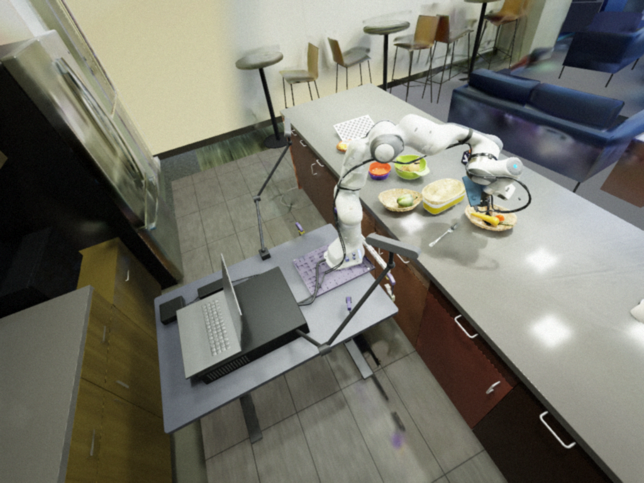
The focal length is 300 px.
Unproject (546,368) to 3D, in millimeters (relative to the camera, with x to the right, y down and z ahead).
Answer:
(762, 431, 1013)

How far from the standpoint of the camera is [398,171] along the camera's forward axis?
177.6 cm

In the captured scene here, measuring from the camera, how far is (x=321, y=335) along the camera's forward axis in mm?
1306

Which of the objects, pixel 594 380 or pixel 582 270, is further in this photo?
pixel 582 270

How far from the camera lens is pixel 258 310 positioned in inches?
52.32

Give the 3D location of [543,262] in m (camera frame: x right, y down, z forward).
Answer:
(0.967, 0.092, 1.300)

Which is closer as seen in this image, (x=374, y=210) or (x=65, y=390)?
(x=65, y=390)

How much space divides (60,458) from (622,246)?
2.339 m

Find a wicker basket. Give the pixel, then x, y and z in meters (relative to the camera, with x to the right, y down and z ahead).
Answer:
[450, 187], at (0.700, -0.296, 1.623)

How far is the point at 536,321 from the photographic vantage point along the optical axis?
3.701 ft

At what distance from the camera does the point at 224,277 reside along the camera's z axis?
1294mm

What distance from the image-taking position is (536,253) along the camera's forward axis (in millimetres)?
1336

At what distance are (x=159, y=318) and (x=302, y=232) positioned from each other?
0.850 metres

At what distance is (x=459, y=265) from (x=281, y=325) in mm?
833

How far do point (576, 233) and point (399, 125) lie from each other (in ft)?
3.375

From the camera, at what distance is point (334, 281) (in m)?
1.478

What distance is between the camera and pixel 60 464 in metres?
1.005

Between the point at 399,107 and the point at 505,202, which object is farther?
the point at 399,107
